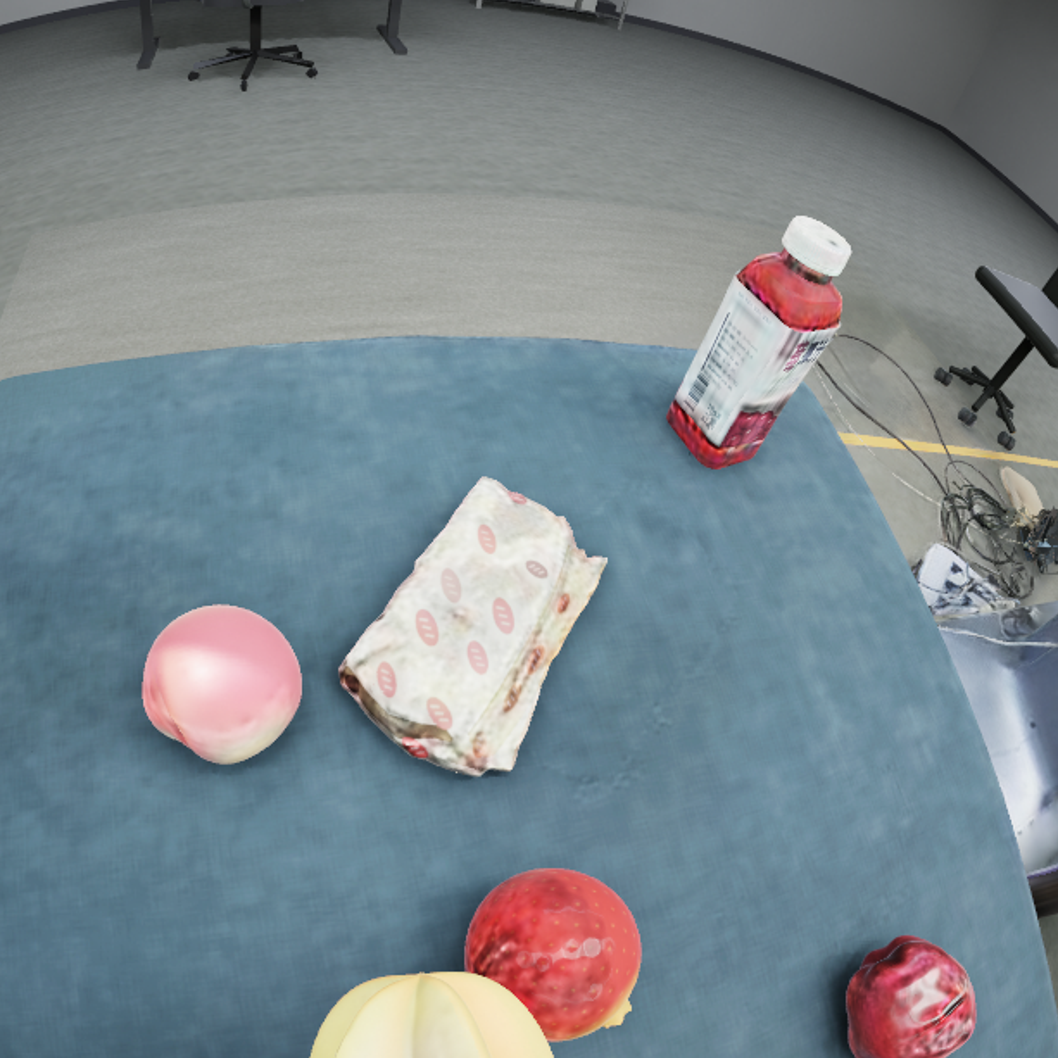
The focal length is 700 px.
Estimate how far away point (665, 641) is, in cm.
39.2
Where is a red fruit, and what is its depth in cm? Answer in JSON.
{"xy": [572, 982], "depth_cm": 23.3}
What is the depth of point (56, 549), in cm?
37.1
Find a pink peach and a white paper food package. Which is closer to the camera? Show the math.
Pink peach: pixel (223, 656), depth ≈ 28.3 cm
White paper food package: pixel (487, 651), depth ≈ 33.5 cm
Depths: 28.3 < 33.5
Closer: pink peach
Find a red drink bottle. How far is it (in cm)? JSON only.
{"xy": [763, 363], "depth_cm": 37.7}
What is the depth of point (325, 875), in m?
0.309
